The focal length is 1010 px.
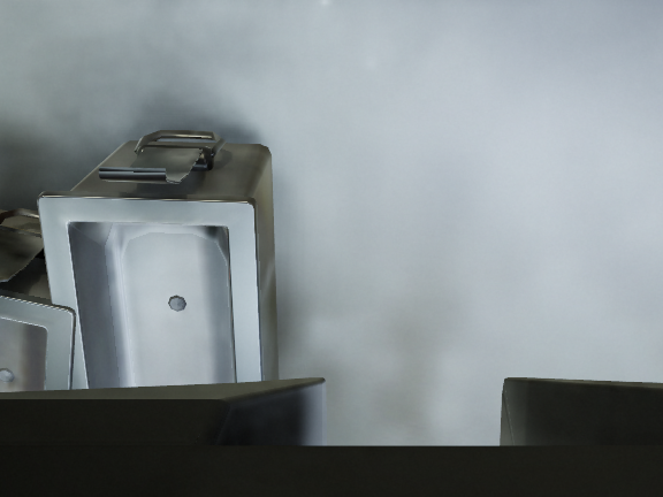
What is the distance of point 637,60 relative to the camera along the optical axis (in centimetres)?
17.2

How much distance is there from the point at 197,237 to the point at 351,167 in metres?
0.03

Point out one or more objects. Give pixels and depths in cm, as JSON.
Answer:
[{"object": "narrow rectangular tray", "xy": [190, 211], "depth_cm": 14.7}]

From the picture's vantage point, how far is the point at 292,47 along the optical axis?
17.2cm

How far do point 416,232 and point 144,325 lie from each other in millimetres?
53

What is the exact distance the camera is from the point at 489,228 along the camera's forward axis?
0.19 metres

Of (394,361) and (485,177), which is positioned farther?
(394,361)

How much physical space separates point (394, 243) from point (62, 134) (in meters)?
0.06

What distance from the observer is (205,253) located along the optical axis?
0.17 meters

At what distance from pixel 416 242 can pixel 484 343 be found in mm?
27

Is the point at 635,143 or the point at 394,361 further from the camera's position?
the point at 394,361

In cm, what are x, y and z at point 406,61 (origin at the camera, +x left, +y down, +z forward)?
(-1.3, -3.2, 17.3)

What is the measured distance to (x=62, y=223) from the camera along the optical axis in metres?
0.15

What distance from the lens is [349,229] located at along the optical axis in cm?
19.0

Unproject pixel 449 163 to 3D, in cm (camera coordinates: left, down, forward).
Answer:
(-2.1, -1.5, 18.2)

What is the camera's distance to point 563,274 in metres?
0.19

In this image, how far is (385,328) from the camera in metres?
0.20
